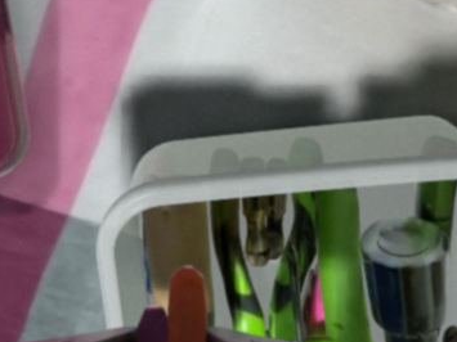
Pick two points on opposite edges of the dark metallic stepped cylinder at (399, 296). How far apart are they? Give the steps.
Real size ≈ 3.0 cm
Opposite edges: (368, 296), (447, 296)
Apparent size = 447 - 368 = 79 px
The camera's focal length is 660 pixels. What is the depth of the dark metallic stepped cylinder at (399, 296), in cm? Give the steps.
Depth = focal length · real size / apparent size = 660 · 3.0 / 79 = 25.1 cm
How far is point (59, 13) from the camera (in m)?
0.249
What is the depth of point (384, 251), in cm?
25.5
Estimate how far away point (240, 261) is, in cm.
27.5
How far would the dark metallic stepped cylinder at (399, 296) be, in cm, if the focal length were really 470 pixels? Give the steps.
Depth = focal length · real size / apparent size = 470 · 3.0 / 79 = 17.8 cm
